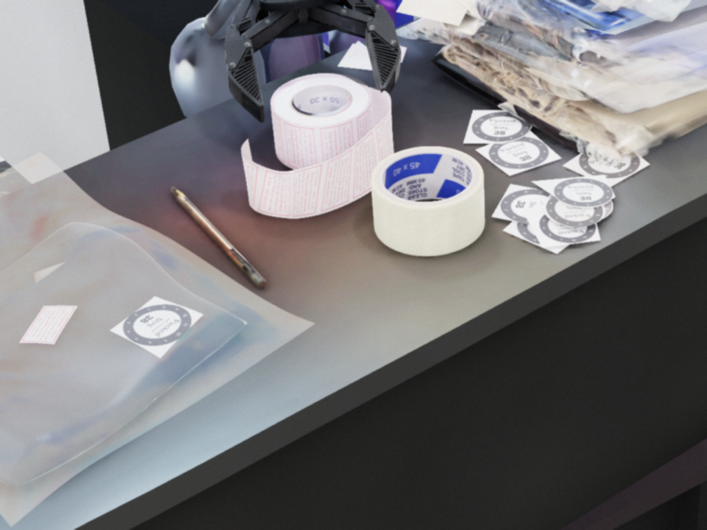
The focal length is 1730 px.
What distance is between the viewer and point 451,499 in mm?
1488

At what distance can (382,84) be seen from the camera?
1.52m

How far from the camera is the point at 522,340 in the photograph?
1.45 m

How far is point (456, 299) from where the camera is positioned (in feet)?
4.44

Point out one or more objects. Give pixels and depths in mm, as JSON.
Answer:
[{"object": "square white sticker", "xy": [498, 120], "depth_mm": 1553}, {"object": "packing tape roll", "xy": [401, 227], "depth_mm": 1389}]

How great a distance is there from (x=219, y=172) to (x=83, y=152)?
1.81m

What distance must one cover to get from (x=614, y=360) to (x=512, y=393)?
122 millimetres

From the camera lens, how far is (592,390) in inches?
60.73

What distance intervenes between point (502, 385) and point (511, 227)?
0.14 metres

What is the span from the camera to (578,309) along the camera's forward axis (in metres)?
1.48

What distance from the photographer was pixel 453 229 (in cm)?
138.8

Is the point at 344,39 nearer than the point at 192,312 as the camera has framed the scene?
No

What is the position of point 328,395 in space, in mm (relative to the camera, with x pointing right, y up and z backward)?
(-18, -96, -1270)

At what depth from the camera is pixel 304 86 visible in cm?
153.2

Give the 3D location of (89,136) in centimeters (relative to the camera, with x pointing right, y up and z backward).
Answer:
(-49.1, 23.8, -322.6)

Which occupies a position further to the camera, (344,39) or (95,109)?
(95,109)

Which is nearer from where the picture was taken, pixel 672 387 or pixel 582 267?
pixel 582 267

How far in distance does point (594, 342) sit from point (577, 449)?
0.12 meters
